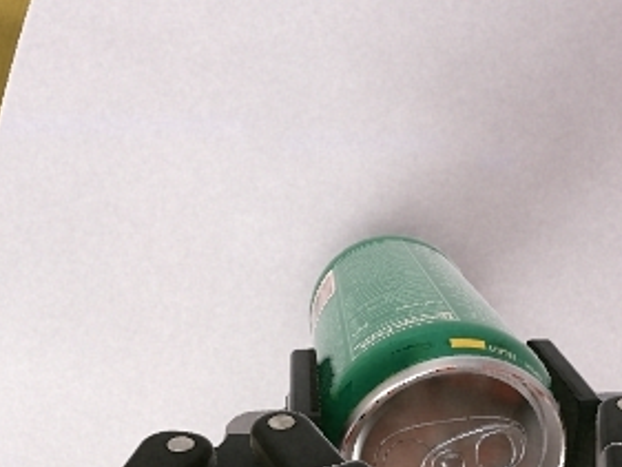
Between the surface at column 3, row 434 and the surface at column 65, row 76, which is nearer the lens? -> The surface at column 65, row 76, by the look of it.
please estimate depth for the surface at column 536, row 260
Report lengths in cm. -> The surface at column 536, row 260 sits about 23.5 centimeters away.
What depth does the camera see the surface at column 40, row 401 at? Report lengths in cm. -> 24.5 centimeters or so.
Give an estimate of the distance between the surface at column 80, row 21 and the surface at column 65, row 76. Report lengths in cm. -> About 2.0 centimeters.
